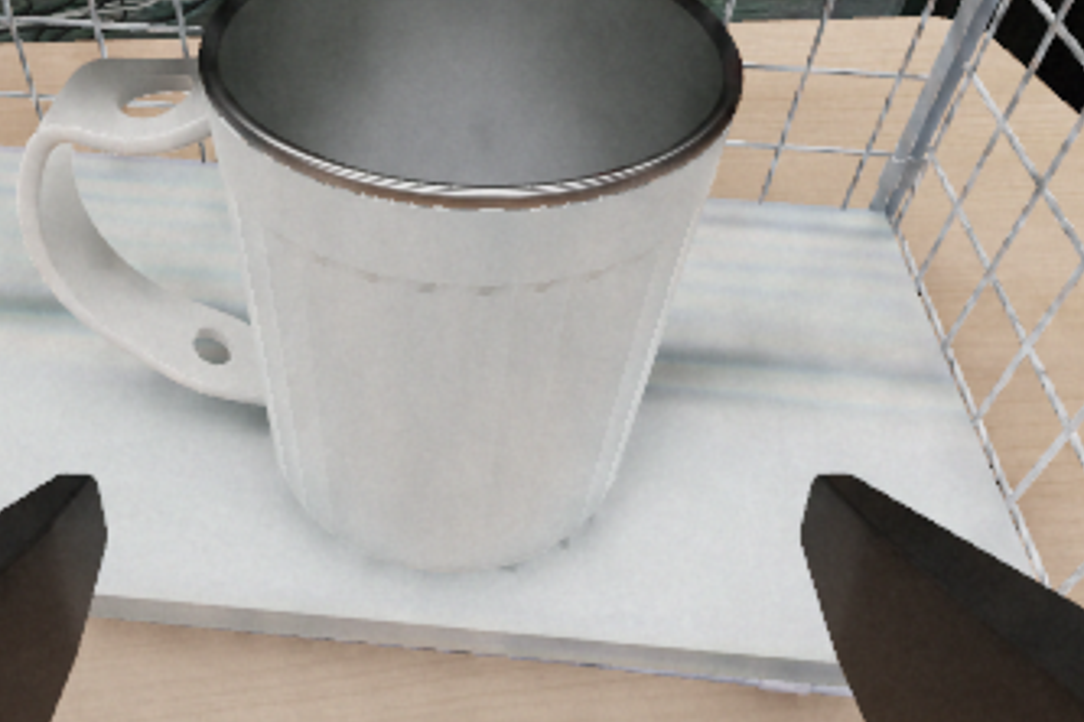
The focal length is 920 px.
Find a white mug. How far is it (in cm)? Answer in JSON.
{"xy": [548, 125], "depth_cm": 19.5}
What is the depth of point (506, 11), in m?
0.18
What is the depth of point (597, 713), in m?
0.19
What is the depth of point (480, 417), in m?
0.15
